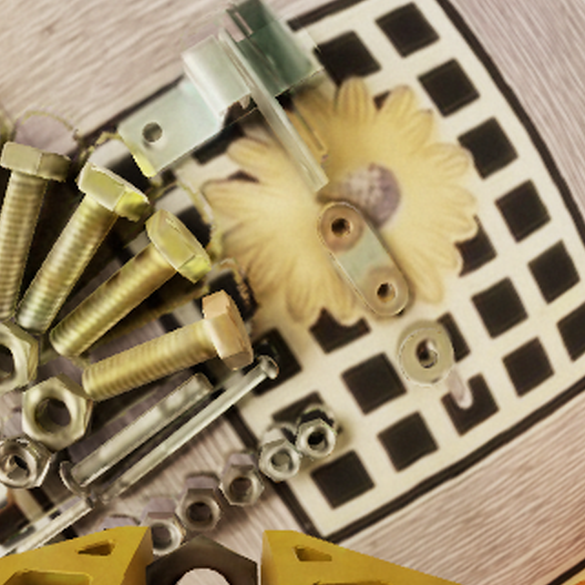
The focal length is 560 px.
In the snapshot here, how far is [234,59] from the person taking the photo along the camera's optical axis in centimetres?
12.9

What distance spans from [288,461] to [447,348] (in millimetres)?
52

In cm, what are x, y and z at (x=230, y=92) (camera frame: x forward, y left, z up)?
(12.7, 1.3, 4.7)

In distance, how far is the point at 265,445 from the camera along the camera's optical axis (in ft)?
0.471

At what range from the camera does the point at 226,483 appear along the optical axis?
0.462 feet

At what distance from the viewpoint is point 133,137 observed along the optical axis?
0.450 ft

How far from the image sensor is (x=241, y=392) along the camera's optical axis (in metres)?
0.140

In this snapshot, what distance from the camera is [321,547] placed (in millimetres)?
79

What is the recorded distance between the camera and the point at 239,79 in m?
0.127

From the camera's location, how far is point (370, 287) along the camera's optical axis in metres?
0.145

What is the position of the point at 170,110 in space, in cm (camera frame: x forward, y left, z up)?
(13.8, 3.0, 4.7)

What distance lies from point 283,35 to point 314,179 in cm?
4.1

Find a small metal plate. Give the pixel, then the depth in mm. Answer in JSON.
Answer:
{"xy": [356, 256], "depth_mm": 145}
